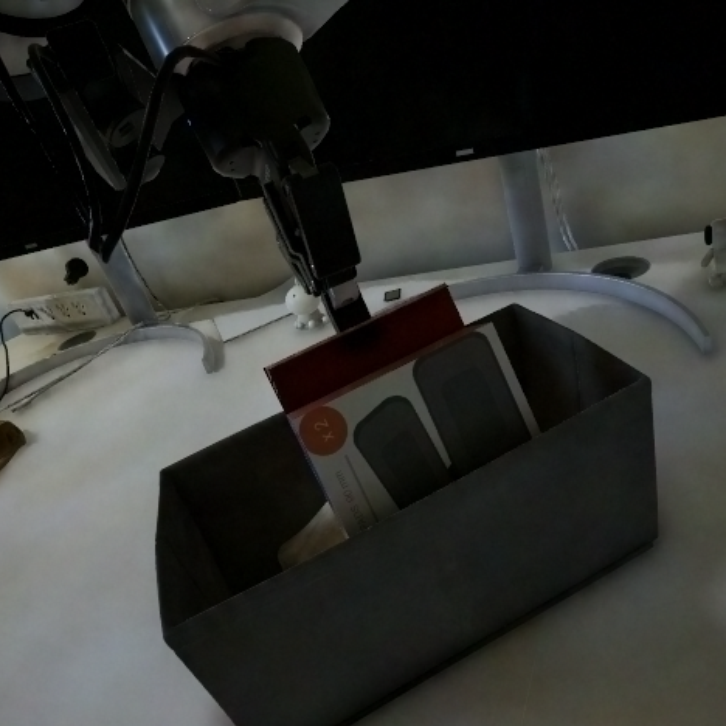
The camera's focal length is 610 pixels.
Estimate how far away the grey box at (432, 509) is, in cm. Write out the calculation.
True size ~ 28.1 cm
Edge pixels: (166, 643), (651, 401)
Size in pixels = sqrt((651 - 166)**2 + (643 - 401)**2) = 542 px
Distance = focal length * true size / size in pixels = 610 * 28.1 / 542 = 31.6 cm
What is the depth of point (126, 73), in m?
0.30
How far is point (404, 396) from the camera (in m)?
0.33
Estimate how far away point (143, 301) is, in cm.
100.0
